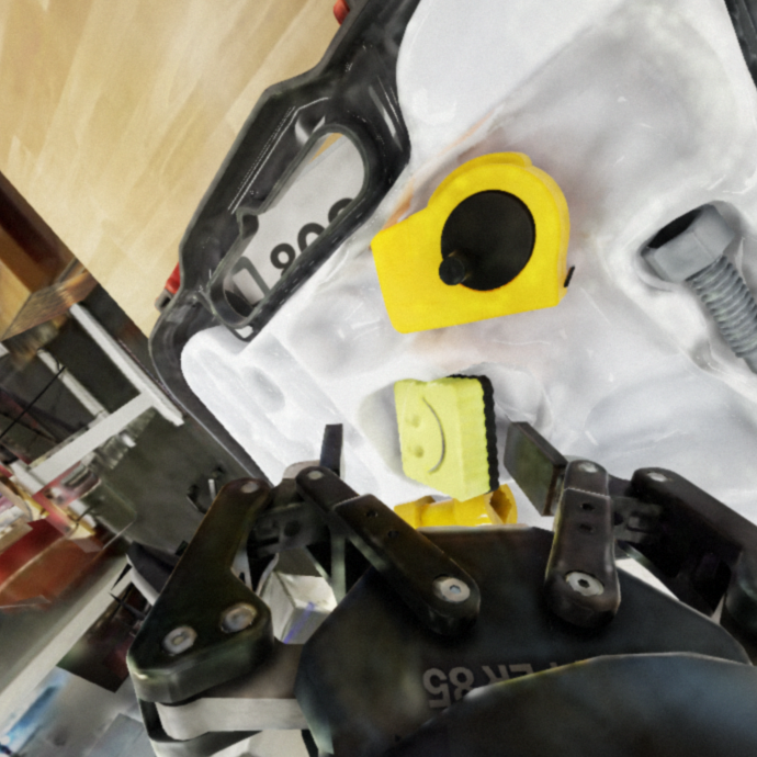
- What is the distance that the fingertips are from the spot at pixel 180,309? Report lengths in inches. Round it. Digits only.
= 6
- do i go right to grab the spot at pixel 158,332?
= no
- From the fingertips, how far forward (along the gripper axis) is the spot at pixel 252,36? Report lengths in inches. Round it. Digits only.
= 7
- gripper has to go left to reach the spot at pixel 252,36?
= yes
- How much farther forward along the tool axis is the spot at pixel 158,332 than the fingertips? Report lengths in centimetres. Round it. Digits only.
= 8
